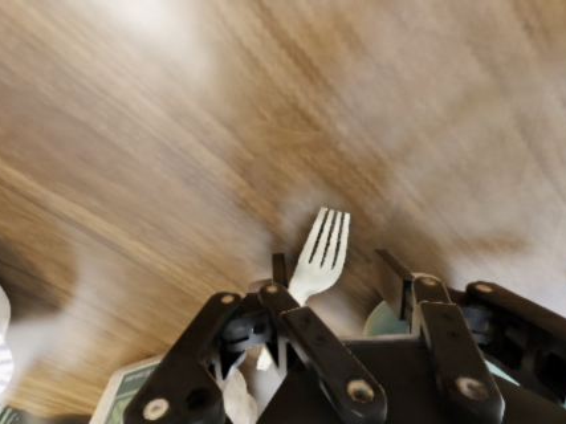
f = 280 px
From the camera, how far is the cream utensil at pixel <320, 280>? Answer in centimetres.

About 16.6 centimetres from the camera.

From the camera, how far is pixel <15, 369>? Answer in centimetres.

About 21.4 centimetres from the camera.

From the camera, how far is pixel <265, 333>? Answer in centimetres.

About 11.6 centimetres from the camera.

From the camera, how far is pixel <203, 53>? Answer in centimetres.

About 11.9 centimetres from the camera.

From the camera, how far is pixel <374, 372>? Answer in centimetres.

About 8.0 centimetres from the camera.

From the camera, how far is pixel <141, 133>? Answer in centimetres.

About 13.3 centimetres from the camera.

